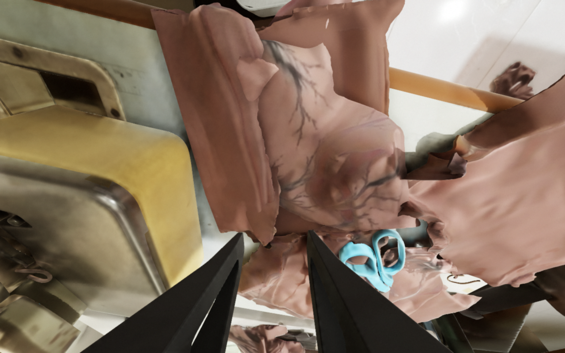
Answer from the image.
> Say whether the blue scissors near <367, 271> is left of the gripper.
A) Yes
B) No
B
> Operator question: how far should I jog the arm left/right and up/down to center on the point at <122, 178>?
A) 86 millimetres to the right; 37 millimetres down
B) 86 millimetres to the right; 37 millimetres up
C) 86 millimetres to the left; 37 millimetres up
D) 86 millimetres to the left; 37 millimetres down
C
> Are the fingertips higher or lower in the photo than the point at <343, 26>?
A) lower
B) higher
A
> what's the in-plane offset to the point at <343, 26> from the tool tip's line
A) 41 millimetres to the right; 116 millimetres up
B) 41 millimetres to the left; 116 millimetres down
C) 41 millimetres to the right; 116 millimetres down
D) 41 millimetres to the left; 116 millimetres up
A
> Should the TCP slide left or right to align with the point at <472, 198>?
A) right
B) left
A
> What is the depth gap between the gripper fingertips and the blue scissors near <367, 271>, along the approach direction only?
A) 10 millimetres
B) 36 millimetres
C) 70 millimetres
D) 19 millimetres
C
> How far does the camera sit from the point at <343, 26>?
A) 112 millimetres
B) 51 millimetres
A
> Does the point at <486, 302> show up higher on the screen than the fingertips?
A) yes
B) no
B
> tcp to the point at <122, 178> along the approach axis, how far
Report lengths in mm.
7 millimetres
